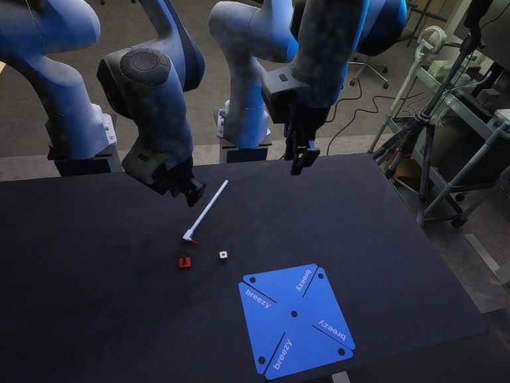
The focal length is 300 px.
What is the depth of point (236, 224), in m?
0.780
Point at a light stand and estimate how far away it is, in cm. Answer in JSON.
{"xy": [408, 139], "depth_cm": 106.9}
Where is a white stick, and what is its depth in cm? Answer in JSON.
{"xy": [188, 235], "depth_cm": 72.7}
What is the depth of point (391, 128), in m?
1.850
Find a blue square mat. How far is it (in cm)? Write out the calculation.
Location: (259, 312)
Edges: (247, 329), (340, 309)
Size in pixels = √((340 − 247)² + (329 − 309)²) = 95 px
Real size ≈ 20.9 cm
Distance from the camera = focal length × real size / size in pixels = 300 × 20.9 / 95 = 66.0 cm
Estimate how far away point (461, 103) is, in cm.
138.2
